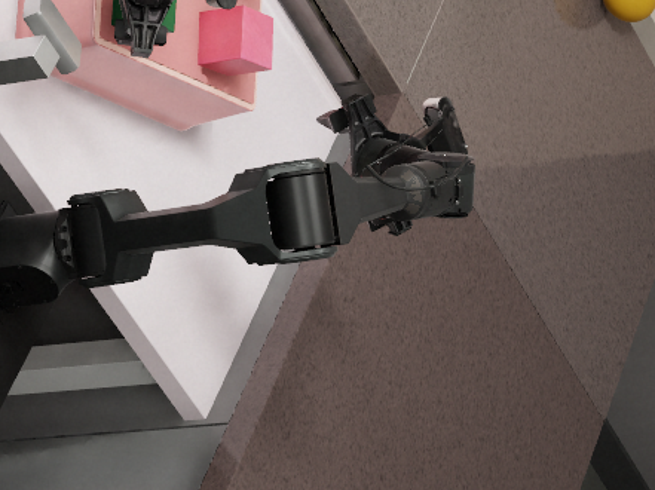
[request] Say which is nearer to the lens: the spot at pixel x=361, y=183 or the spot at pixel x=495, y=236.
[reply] spot at pixel x=361, y=183
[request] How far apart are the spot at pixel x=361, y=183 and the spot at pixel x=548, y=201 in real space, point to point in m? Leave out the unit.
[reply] 1.06
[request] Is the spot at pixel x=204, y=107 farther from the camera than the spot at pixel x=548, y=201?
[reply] no
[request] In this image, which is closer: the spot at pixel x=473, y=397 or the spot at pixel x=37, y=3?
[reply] spot at pixel x=37, y=3
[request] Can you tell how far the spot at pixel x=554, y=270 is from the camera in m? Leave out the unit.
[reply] 4.14
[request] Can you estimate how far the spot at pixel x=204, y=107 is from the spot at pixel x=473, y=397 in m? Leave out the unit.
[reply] 0.59
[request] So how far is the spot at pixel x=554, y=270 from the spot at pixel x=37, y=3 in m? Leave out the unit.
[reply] 1.28
